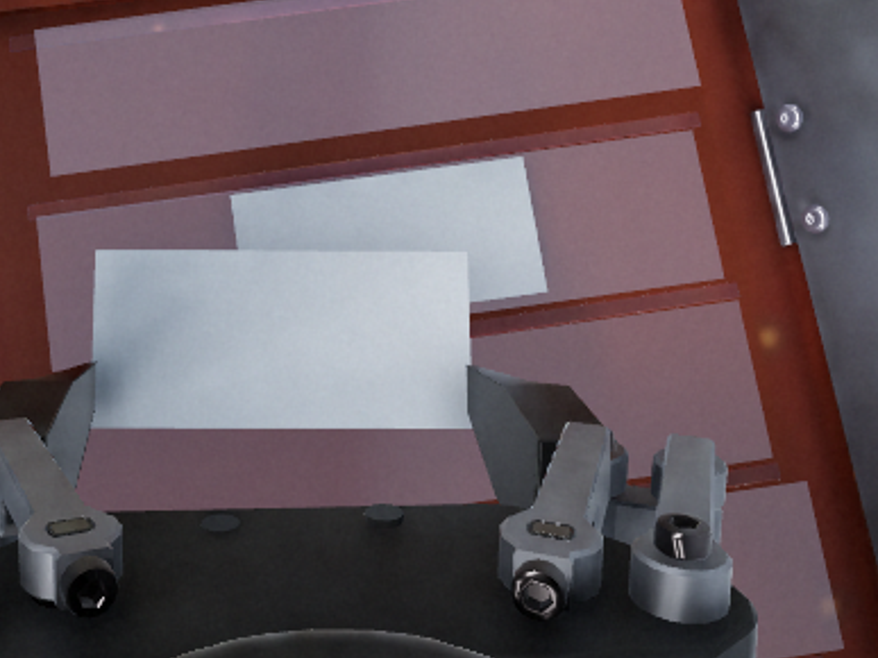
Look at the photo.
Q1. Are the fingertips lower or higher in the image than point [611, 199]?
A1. lower

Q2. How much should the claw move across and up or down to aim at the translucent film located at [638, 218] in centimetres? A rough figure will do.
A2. right: 9 cm, up: 2 cm

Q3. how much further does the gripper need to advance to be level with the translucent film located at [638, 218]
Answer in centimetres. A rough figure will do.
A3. about 6 cm

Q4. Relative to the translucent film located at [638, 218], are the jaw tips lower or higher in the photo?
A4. lower

